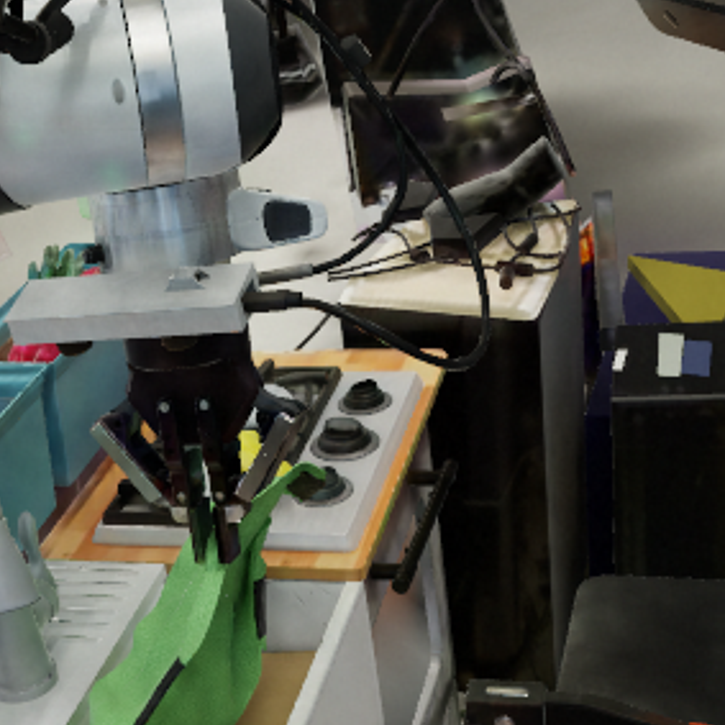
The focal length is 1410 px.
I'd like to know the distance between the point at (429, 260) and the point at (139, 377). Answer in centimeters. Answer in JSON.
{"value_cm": 91.0}
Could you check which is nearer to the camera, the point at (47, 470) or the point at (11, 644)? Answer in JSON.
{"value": "point at (11, 644)"}
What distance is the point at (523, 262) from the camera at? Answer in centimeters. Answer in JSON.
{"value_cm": 163.7}
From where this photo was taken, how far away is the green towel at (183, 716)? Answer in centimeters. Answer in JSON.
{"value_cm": 99.9}
